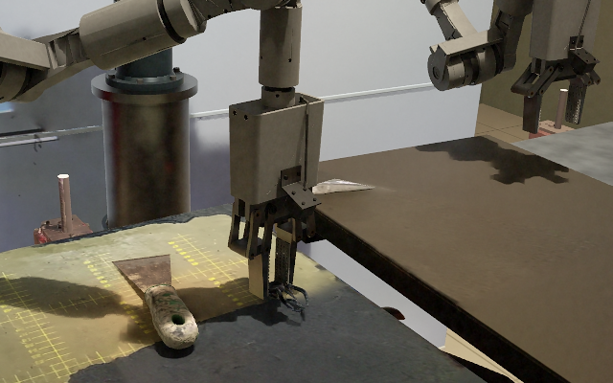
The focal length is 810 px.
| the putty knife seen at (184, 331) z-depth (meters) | 0.8 |
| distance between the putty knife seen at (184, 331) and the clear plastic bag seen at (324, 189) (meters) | 0.4 |
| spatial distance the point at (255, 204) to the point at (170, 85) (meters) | 0.5 |
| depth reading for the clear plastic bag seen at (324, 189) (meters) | 1.1 |
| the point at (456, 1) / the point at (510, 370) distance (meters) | 0.7 |
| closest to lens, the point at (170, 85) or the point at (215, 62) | point at (170, 85) |
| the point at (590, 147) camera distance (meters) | 1.5 |
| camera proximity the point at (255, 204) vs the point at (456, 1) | point at (255, 204) |
